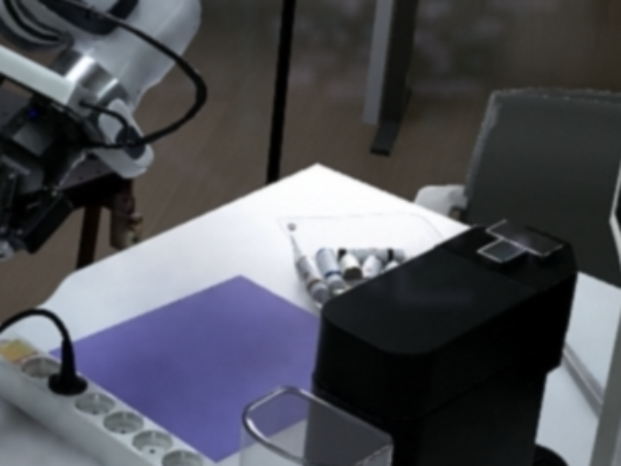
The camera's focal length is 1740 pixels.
Who's farther from the camera here, the spot at pixel (450, 206) or the white power strip seen at (16, 376)?
spot at pixel (450, 206)
Which is nearer to the camera, would you say: the spot at pixel (235, 306) or the black coffee machine seen at (460, 381)?
black coffee machine seen at (460, 381)
does the spot at pixel (20, 390) exceed 2.4 ft in distance from the camera
yep
